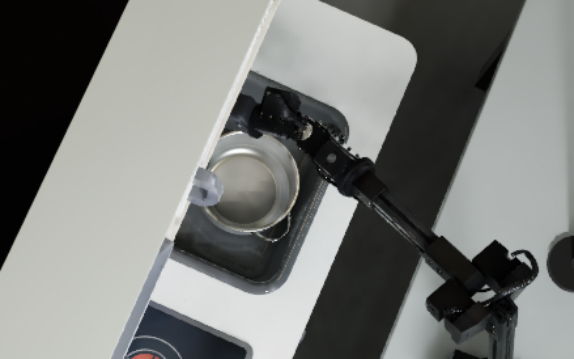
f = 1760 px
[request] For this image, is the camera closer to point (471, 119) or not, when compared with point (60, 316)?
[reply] no
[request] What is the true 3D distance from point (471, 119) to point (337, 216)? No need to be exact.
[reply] Estimated: 2 ft.
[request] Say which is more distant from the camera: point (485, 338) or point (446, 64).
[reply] Point (446, 64) is farther.
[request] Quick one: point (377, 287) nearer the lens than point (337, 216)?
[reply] no
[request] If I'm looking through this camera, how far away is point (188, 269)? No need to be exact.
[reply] Its depth is about 7 ft.
